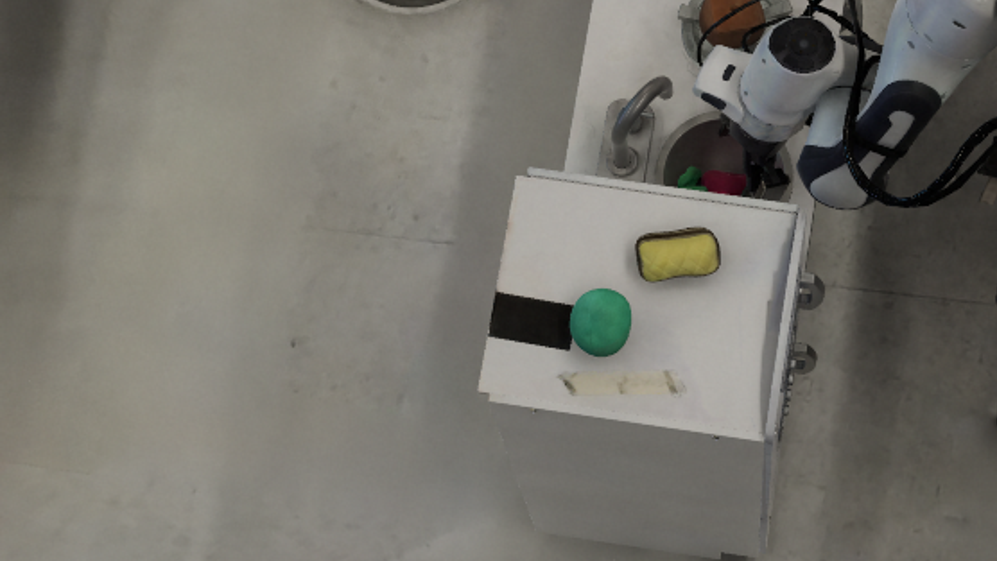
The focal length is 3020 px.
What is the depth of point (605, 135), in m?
3.601
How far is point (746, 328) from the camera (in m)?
3.151
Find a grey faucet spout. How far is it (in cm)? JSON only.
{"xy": [617, 133], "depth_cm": 347.0}
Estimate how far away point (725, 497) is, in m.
3.462
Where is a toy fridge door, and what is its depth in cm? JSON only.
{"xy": [784, 339], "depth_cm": 309.5}
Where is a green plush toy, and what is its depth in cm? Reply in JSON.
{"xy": [606, 327], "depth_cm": 309.8}
